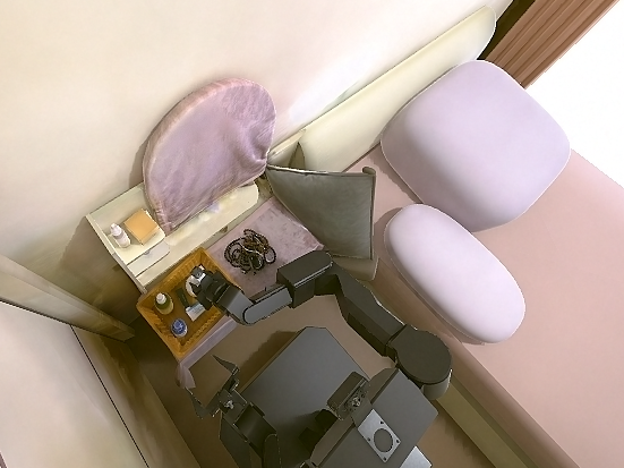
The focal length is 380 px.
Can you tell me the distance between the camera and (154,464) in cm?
109.6

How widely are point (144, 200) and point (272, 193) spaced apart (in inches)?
24.00

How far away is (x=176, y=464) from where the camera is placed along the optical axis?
135.3 cm

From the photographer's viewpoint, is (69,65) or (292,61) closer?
(69,65)

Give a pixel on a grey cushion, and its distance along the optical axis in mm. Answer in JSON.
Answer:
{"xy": [316, 196], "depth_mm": 1300}

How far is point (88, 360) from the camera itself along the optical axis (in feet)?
3.382

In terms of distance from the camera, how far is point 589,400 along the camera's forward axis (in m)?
1.760

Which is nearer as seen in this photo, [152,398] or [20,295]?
[20,295]

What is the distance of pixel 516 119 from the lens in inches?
67.04

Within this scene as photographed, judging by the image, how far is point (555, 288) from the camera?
6.210 feet

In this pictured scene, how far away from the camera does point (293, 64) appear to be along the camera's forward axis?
0.966m

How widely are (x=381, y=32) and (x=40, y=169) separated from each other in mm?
1117

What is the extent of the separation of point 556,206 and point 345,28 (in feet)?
5.053

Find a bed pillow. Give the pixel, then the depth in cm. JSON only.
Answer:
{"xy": [472, 309], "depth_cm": 159.1}

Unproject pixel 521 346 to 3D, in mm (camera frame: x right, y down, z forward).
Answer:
(796, 397, 1765)

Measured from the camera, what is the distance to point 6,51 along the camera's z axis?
14.87 inches

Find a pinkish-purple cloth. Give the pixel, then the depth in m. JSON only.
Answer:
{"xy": [216, 127], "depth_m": 0.835}

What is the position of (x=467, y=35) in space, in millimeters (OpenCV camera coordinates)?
(731, -990, 1811)

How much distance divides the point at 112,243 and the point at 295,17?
70.4 cm

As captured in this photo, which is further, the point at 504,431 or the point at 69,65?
the point at 504,431
